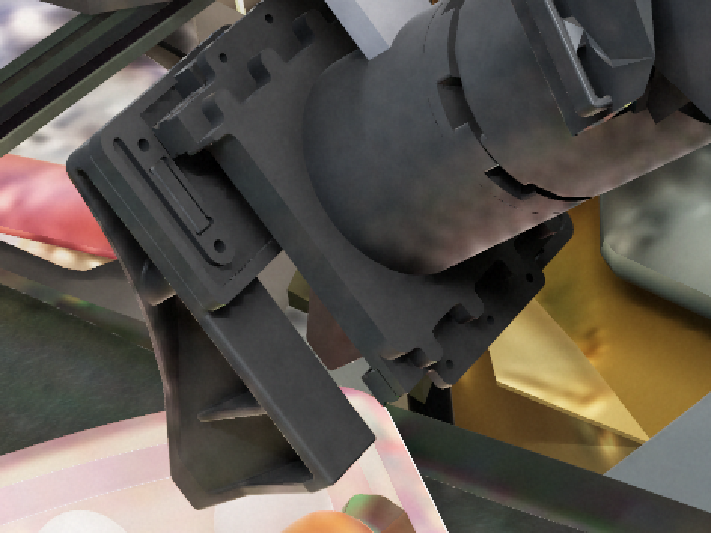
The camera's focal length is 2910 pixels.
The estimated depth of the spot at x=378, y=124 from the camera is 26.3 inches.
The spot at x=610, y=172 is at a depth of 25.4 inches.
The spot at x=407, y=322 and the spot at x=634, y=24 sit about 6.0 inches from each other.
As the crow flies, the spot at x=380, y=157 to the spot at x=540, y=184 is 1.6 inches.
